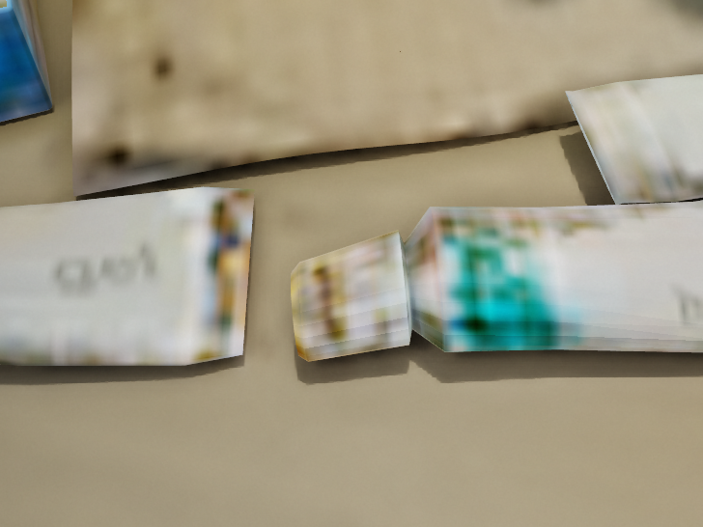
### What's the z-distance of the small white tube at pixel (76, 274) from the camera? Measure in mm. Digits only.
180

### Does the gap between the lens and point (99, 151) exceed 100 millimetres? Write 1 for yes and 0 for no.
1

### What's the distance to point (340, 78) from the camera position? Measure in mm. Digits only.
196

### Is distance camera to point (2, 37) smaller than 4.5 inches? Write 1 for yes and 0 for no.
0

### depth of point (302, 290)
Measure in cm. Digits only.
16.8

